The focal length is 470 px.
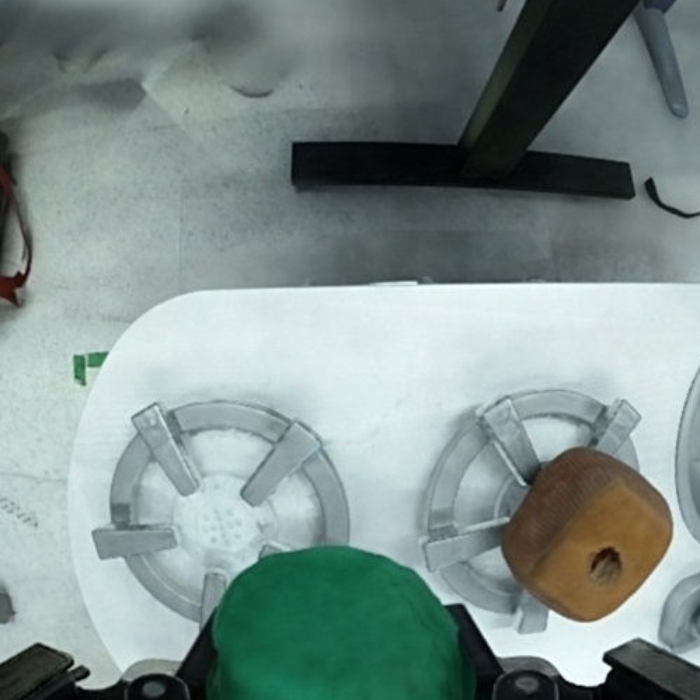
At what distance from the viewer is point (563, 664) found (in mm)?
235

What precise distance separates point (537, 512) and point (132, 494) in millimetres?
201

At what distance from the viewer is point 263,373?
24.0 centimetres

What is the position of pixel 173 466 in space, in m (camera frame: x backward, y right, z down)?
(-0.211, -0.085, 0.058)

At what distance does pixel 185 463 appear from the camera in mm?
212

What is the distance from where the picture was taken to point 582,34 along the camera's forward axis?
0.32m

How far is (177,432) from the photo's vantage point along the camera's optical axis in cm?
21.8

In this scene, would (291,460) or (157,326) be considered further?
(157,326)

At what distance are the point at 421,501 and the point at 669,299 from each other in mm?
200

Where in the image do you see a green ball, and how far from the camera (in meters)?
(369, 638), 0.078 meters

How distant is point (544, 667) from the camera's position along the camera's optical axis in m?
0.08

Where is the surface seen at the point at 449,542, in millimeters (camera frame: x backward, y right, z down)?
(-212, 49, 95)

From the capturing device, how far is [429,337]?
0.797 feet

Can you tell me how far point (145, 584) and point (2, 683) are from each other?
198 mm

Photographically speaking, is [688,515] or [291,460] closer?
[291,460]

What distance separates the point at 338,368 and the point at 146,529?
0.13m

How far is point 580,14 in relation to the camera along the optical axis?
0.975 feet
